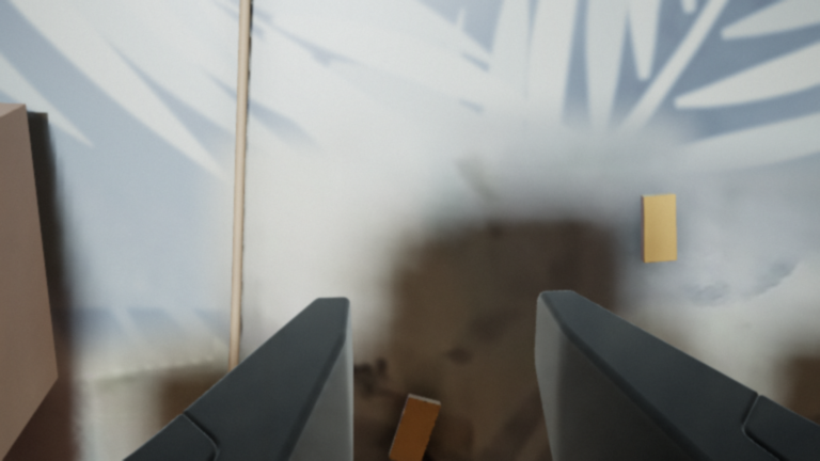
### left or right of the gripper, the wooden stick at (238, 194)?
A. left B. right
A

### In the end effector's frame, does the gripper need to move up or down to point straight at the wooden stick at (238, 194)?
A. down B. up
A

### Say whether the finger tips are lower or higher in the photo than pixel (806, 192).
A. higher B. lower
B

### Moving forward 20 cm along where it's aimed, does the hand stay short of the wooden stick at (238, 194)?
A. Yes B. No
B

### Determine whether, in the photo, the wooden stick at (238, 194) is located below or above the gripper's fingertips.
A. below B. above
B

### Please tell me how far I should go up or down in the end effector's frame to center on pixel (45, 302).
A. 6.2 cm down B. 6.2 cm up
A

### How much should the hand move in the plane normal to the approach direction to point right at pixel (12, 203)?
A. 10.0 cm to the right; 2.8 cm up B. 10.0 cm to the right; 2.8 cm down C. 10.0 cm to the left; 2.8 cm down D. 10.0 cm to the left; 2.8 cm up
C

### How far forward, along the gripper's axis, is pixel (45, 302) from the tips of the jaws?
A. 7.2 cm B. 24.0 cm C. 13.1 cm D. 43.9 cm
C

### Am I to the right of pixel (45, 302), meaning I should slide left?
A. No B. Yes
B

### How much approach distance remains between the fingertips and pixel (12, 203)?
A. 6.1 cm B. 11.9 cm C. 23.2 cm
B

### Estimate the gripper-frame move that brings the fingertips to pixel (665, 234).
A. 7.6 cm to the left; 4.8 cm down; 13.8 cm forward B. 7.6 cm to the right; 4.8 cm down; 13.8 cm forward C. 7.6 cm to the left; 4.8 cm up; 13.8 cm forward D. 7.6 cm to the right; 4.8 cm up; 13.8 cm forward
B

